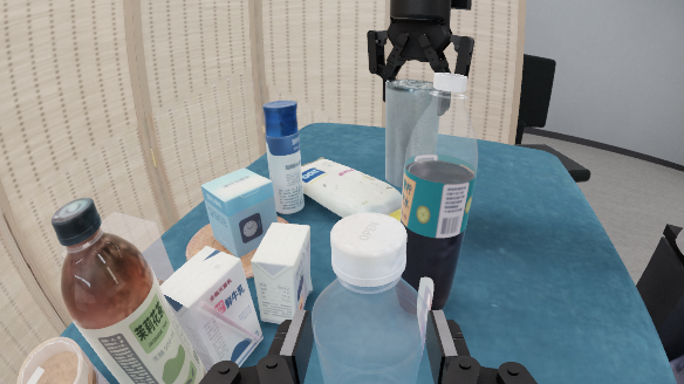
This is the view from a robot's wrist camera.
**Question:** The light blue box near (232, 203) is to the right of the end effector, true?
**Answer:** No

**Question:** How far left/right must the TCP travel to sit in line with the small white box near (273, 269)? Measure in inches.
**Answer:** 3.4 in to the left

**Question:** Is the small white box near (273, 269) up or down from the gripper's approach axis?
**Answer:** Down

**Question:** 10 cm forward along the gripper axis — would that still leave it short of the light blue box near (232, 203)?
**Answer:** Yes

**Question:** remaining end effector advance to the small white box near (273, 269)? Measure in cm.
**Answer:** 11.8 cm

